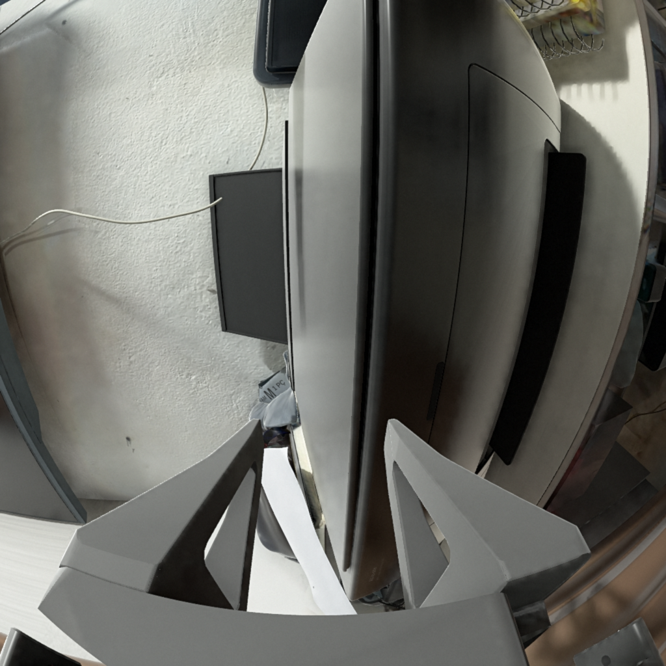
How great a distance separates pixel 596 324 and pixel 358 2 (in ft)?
0.662

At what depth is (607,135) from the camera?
0.122 m

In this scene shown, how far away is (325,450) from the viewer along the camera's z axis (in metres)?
0.225

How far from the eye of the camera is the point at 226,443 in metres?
0.085

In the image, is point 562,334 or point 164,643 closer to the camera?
point 164,643

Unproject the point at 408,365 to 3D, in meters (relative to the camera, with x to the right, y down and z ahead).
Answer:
(0.029, 0.012, 0.127)

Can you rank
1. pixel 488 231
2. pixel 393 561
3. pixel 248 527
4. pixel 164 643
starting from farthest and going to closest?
pixel 393 561
pixel 488 231
pixel 248 527
pixel 164 643

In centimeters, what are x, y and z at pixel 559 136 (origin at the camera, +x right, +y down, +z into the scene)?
(14.2, -12.4, 15.2)

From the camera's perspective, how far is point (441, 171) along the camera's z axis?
0.100 meters

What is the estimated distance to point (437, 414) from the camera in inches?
5.88

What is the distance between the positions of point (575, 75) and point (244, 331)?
1.556 feet

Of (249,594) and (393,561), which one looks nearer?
(393,561)

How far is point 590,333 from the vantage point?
162 millimetres

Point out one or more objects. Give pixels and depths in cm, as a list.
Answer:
- spiral notebook (540, 32): 12.1 cm
- white paper (290, 517): 39.2 cm

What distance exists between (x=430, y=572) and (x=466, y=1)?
0.194m

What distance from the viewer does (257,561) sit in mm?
532

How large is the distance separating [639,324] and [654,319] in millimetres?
271

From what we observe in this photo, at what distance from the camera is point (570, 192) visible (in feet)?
0.514
